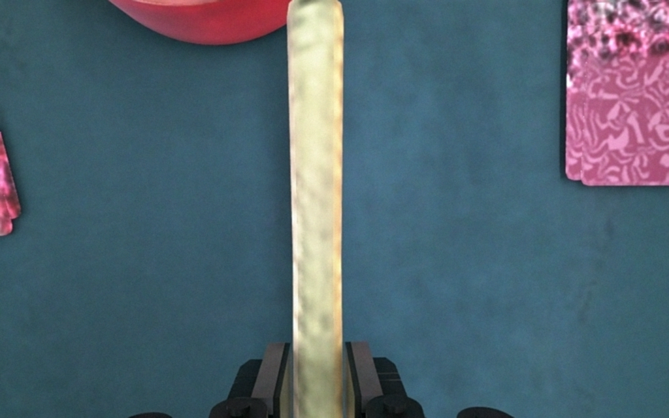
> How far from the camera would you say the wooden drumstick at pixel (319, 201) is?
Around 0.132 metres
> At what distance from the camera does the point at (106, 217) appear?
Around 0.190 metres
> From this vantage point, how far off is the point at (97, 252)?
Around 0.192 metres
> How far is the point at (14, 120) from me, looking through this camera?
Around 0.186 metres
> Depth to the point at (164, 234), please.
Around 0.192 metres
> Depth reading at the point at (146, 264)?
Around 0.193 metres
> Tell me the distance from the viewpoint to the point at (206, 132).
Around 0.188 metres
